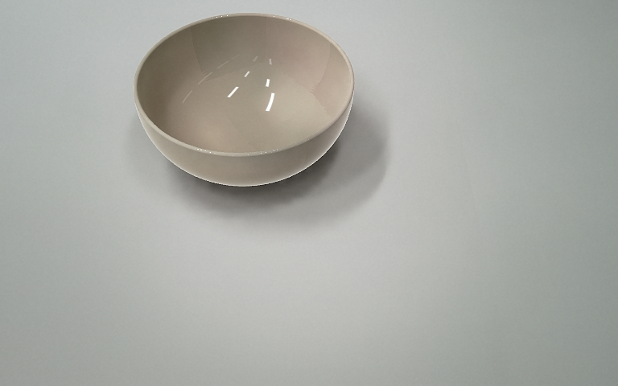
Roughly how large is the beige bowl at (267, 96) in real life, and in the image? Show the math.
Actual span ≈ 15.1 cm
Edges: (134, 99), (352, 99)
Apparent span = 352 - 134 = 218 px
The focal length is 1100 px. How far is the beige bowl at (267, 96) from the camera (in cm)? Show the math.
Distance from the camera = focal length × actual span / apparent span = 1100 × 15.1 / 218 = 76.2 cm
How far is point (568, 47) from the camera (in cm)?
88.2
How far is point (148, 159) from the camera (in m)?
0.794
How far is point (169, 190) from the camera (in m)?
0.772
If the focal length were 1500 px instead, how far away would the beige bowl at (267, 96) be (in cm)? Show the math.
Distance from the camera = focal length × actual span / apparent span = 1500 × 15.1 / 218 = 103.9 cm
